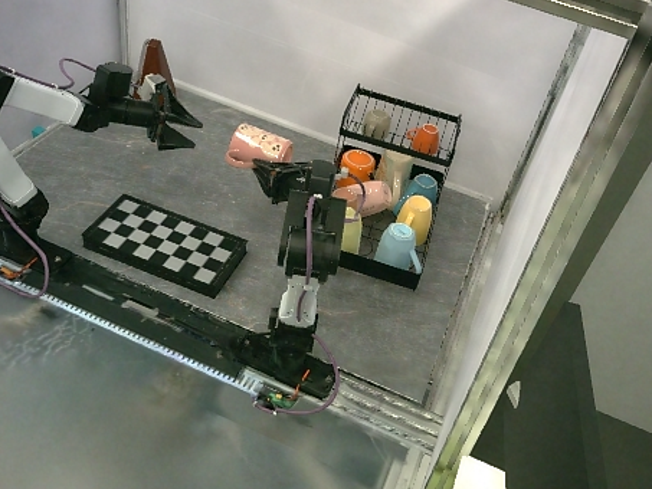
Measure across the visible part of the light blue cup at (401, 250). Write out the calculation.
Real size ≈ 9.3 cm
Opposite edges: (396, 267), (410, 227)
Size in pixels = √((410 − 396)² + (267 − 227)²) = 42 px
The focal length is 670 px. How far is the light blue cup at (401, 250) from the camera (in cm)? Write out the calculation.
Distance = focal length × real size ÷ size in pixels = 670 × 9.3 ÷ 42 = 148.4 cm
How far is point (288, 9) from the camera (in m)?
1.760
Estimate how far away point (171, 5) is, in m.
1.884
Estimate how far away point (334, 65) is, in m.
1.807
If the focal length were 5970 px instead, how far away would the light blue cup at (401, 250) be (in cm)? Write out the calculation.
Distance = focal length × real size ÷ size in pixels = 5970 × 9.3 ÷ 42 = 1321.9 cm
